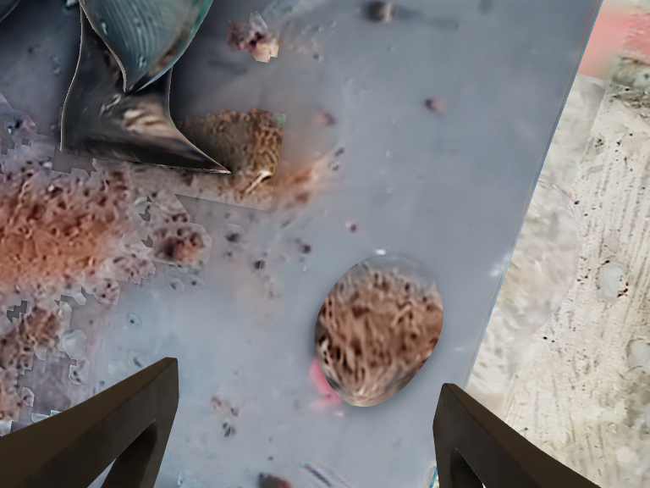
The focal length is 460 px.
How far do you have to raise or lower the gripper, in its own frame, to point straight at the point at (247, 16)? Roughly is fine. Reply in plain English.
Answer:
Seen from the wrist camera, the point at (247, 16) sits off the gripper axis vertically, at 9 centimetres up.
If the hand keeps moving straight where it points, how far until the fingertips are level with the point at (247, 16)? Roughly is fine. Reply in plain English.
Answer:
Moving straight along its axis, the tool tip reaches the level of the point at (247, 16) after 14 centimetres.
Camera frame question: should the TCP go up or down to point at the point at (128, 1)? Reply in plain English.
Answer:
In my own camera frame, to point at the point at (128, 1) I have to go up.
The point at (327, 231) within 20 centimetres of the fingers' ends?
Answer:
Yes
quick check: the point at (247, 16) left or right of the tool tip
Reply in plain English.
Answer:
Horizontally, the point at (247, 16) is offset from the gripper to the left.
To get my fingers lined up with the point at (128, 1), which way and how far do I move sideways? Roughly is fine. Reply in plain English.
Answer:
Compared with the fingertips, the point at (128, 1) sits off to the side by 7 centimetres left.
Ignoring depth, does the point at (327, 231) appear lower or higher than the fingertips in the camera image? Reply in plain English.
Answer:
The point at (327, 231) is higher in the camera image.
